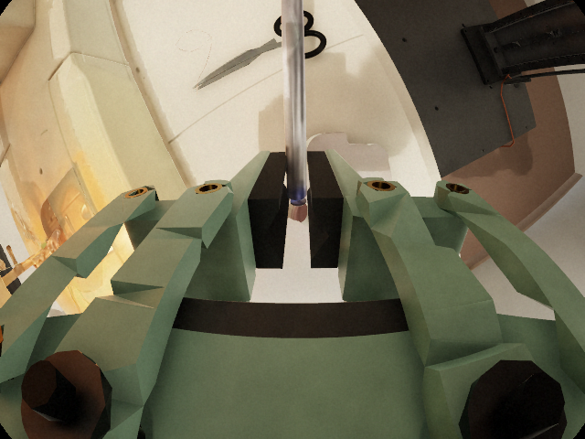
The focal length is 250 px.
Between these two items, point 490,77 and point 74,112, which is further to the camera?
point 490,77

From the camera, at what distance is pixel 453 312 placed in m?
0.02

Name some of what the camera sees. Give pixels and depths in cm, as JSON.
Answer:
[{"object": "clear pen", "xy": [292, 100], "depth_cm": 8.2}, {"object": "scissors", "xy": [217, 75], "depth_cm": 16.3}]

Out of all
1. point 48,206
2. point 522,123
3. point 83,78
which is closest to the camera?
point 83,78

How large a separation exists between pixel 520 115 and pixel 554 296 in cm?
86.0

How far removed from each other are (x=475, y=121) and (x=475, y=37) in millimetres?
246

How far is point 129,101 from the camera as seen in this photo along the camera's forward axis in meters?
0.14

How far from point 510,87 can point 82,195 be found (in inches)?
36.26

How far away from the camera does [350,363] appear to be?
0.02 meters

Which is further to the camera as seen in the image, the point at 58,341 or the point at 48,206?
the point at 48,206

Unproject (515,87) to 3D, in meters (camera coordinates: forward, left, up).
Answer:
(0.437, -0.666, 0.394)

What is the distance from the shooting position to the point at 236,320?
0.03 m

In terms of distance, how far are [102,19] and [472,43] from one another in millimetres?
760

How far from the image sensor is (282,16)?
2.69 inches

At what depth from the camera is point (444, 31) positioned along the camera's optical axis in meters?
0.42

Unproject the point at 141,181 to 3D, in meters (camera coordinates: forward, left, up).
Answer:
(0.137, 0.098, 0.024)

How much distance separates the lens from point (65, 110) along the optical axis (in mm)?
100

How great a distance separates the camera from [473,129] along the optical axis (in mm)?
499
